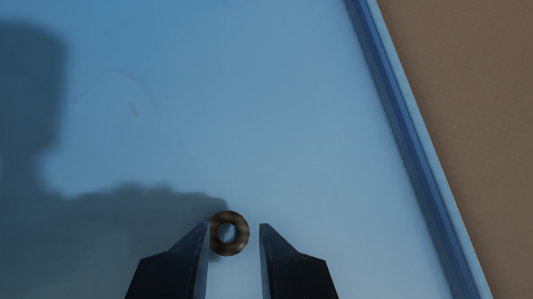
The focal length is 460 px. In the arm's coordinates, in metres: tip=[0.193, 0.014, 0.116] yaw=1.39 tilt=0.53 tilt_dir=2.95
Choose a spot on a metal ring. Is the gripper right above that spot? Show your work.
Metal ring: pixel (230, 217)
Where the gripper would land: (234, 234)
Gap right in the image ≈ -0.001 m
Gap up in the image ≈ 0.005 m
Image right, in the arm's axes = (cos(yaw), sin(yaw)) = (cos(1.39), sin(1.39)) = (0.180, 0.984)
Image up, in the arm's axes = (-sin(yaw), cos(yaw)) = (-0.984, 0.180)
Move = gap right · image right + gap up · image up = -0.001 · (0.180, 0.984) + 0.005 · (-0.984, 0.180) = (-0.005, 0.000) m
New position = tip + move = (0.193, 0.014) + (-0.005, 0.000) = (0.188, 0.014) m
Length of the move = √((-0.005)² + 0.000²) = 0.005 m
Lined up (within 0.02 m)? 0.005 < 0.02, so yes
